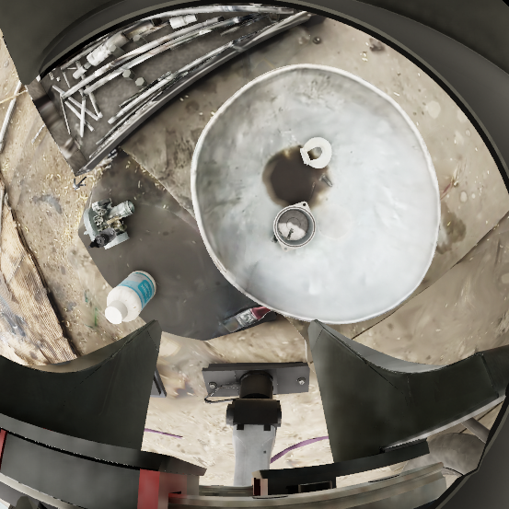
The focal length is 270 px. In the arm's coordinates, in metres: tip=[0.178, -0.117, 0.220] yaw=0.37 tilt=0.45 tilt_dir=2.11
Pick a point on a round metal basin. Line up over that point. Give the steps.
Round metal basin: pixel (369, 130)
Going straight down, the gripper lands at: (248, 233)
Gap right in the image: about 0.148 m
Gap up in the image: about 0.145 m
Image right, in the arm's axes = (cos(yaw), sin(yaw)) = (cos(0.37), sin(0.37)) = (0.932, 0.362)
Image up, in the arm's axes = (-sin(yaw), cos(yaw)) = (-0.362, 0.932)
Move = gap right * image right + gap up * image up = 0.148 * (0.932, 0.362) + 0.145 * (-0.362, 0.932) = (0.085, 0.189) m
New position = tip + move = (0.178, -0.117) + (0.085, 0.189) = (0.263, 0.072) m
Length of the move = sqrt(0.085^2 + 0.189^2) = 0.207 m
Lined up to begin with (within 0.02 m)? 0.207 >= 0.02, so no
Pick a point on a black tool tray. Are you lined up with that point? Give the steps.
Black tool tray: pixel (160, 63)
Going straight down, the gripper lands at: (248, 233)
Gap right in the image: about -0.125 m
Gap up in the image: about 0.250 m
Image right, in the arm's axes = (cos(yaw), sin(yaw)) = (cos(0.37), sin(0.37)) = (0.932, 0.362)
Image up, in the arm's axes = (-sin(yaw), cos(yaw)) = (-0.362, 0.932)
Move = gap right * image right + gap up * image up = -0.125 * (0.932, 0.362) + 0.250 * (-0.362, 0.932) = (-0.207, 0.188) m
New position = tip + move = (0.178, -0.117) + (-0.207, 0.188) = (-0.029, 0.071) m
Length of the move = sqrt((-0.207)^2 + 0.188^2) = 0.280 m
Lined up (within 0.02 m)? 0.280 >= 0.02, so no
